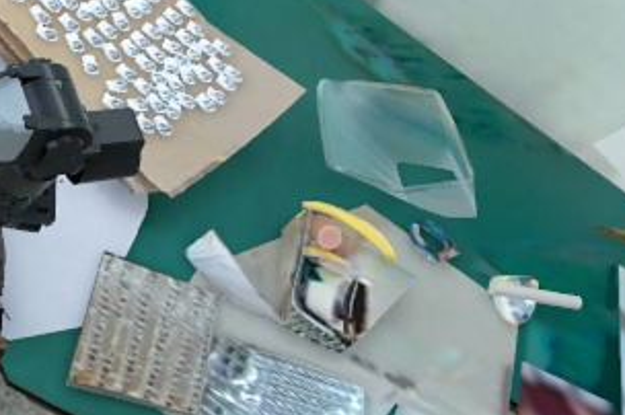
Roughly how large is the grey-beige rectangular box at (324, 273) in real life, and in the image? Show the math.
True size ≈ 19.3 cm
Edges: (281, 230), (374, 322)
Size in the image = √((374 - 281)² + (322 - 230)²) = 131 px
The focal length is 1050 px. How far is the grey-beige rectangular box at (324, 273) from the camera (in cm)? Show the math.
Distance = focal length × true size / size in the image = 1050 × 19.3 / 131 = 154.7 cm
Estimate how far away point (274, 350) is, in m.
1.456
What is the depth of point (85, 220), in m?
1.395
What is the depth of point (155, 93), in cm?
142.6
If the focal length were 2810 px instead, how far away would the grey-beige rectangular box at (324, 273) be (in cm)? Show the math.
Distance = focal length × true size / size in the image = 2810 × 19.3 / 131 = 414.0 cm
